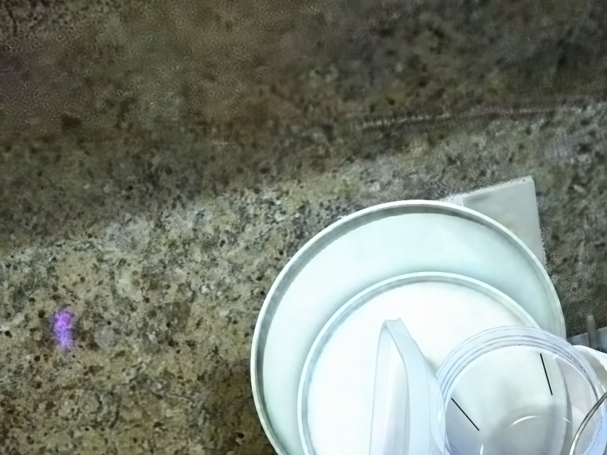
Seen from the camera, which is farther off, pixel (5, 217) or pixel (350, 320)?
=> pixel (5, 217)
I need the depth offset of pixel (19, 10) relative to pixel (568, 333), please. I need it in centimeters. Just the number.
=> -11.7
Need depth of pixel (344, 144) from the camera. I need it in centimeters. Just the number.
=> 64.1
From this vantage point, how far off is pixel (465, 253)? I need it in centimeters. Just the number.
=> 53.7
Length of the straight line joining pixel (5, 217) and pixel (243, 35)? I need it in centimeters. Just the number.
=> 28.3
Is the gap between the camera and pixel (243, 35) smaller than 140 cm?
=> Yes
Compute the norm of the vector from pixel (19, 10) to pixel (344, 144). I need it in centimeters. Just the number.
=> 32.0
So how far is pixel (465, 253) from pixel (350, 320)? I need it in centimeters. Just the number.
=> 11.0
